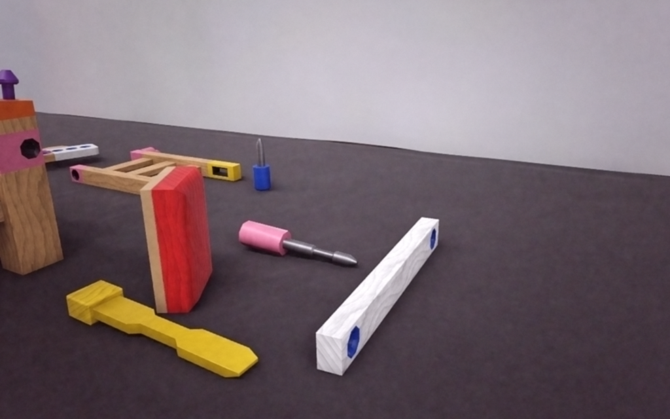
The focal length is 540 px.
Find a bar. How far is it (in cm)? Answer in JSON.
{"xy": [404, 256], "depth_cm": 32.8}
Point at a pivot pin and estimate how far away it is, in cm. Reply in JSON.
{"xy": [268, 234], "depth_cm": 38.0}
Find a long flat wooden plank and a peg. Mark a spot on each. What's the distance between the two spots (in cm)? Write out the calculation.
Long flat wooden plank: at (74, 150), depth ≈ 65.0 cm
Peg: at (259, 173), depth ≈ 52.9 cm
Difference in the image plane ≈ 24.3 cm
Depth difference = 65.0 - 52.9 = 12.1 cm
Distance = sqrt(difference in the image plane^2 + depth difference^2) = sqrt(24.3^2 + 12.1^2) = 27.1 cm
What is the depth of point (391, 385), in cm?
24.4
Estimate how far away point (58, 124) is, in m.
0.94
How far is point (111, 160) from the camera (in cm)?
67.5
